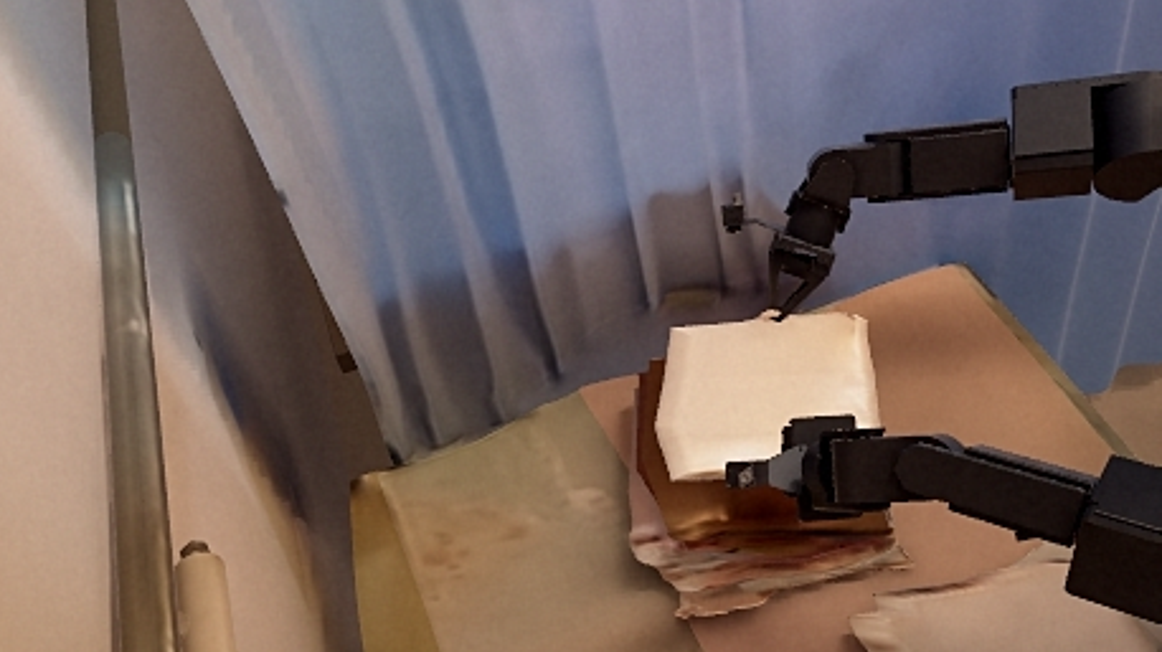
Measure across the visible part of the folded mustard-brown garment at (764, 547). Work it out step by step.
Actual size ≈ 18.8 cm
Opposite edges: (685, 547), (851, 547)
Size in pixels = 851 - 685 = 166 px
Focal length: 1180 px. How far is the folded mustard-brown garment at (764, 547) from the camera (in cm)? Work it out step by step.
Depth = focal length * actual size / size in pixels = 1180 * 18.8 / 166 = 133.6 cm
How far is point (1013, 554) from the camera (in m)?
1.33
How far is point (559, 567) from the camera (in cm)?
145.0
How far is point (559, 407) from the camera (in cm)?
162.0
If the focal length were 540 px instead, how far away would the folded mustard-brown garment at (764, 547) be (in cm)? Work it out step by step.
Depth = focal length * actual size / size in pixels = 540 * 18.8 / 166 = 61.2 cm
